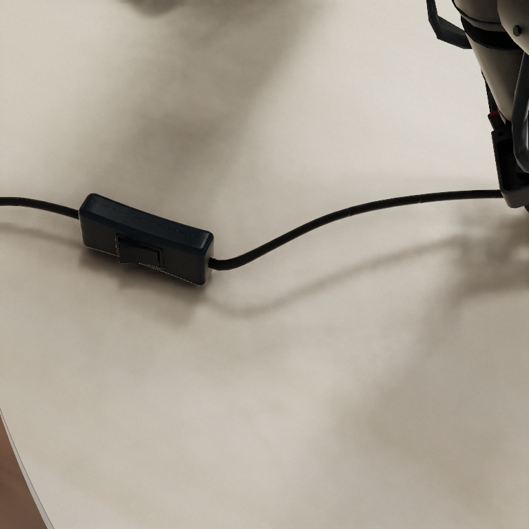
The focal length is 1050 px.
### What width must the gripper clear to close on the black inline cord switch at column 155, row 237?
A grasp on the black inline cord switch at column 155, row 237 requires a jaw opening of about 2.2 cm.

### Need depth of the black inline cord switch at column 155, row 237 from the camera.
In this image, the depth of the black inline cord switch at column 155, row 237 is roughly 44.3 cm.

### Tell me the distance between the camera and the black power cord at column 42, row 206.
The black power cord at column 42, row 206 has a depth from the camera of 46.3 cm.

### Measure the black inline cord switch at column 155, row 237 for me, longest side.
Measured end to end, the black inline cord switch at column 155, row 237 is approximately 6.0 cm.

